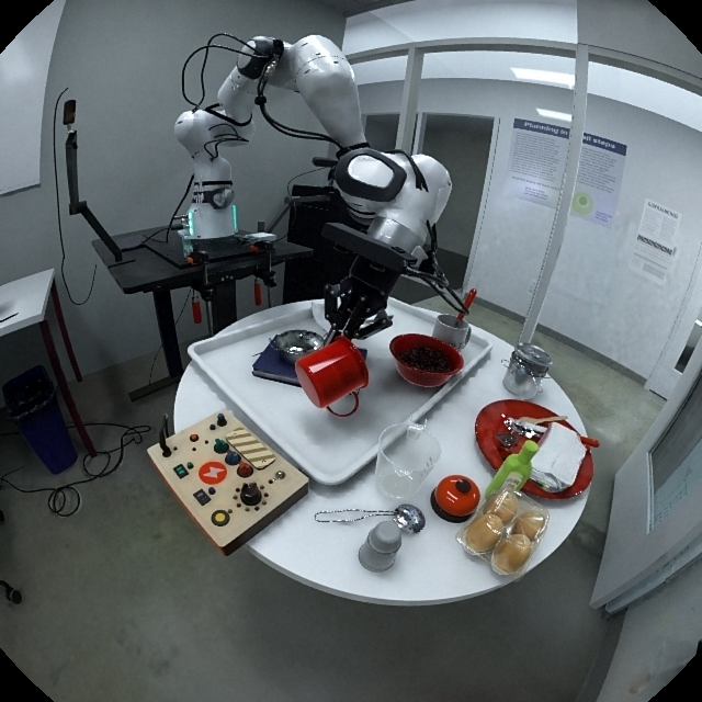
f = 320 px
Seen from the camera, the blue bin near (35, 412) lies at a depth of 0.78 meters.
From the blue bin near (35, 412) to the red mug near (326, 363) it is 1.27 meters.
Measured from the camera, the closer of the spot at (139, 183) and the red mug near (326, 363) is the red mug near (326, 363).
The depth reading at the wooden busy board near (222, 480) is 0.36 meters.
